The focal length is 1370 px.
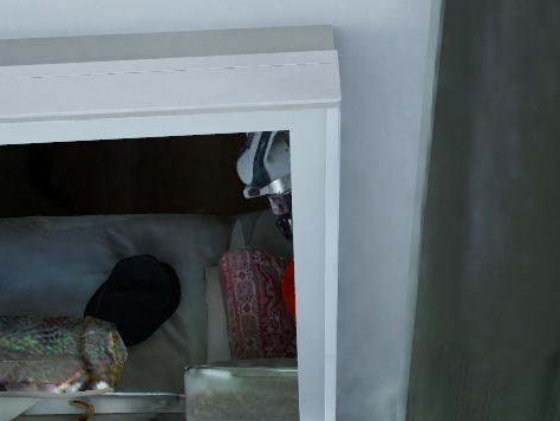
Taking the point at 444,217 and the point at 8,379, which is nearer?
the point at 444,217

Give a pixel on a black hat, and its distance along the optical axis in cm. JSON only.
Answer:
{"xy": [151, 291], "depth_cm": 338.0}

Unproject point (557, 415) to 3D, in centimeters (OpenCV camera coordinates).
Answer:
(53.3, 39.4, 264.2)

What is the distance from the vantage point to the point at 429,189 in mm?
2163

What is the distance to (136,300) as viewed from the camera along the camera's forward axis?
3.356m

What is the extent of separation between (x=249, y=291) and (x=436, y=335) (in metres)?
0.892

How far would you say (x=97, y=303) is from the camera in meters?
3.390

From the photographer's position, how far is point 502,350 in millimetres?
2414

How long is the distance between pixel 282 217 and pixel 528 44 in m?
1.492

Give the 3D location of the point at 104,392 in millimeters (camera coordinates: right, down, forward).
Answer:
(-365, 377, 2873)

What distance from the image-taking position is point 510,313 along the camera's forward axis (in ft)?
7.650

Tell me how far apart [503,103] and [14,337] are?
4.475 feet

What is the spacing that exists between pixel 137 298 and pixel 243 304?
0.276m

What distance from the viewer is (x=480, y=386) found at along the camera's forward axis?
8.308 ft

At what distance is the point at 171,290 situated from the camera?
11.246 feet

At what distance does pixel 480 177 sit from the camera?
216.1 centimetres

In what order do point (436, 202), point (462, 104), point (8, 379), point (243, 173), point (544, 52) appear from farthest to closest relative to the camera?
point (243, 173), point (8, 379), point (436, 202), point (462, 104), point (544, 52)

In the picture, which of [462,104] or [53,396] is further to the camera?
[53,396]
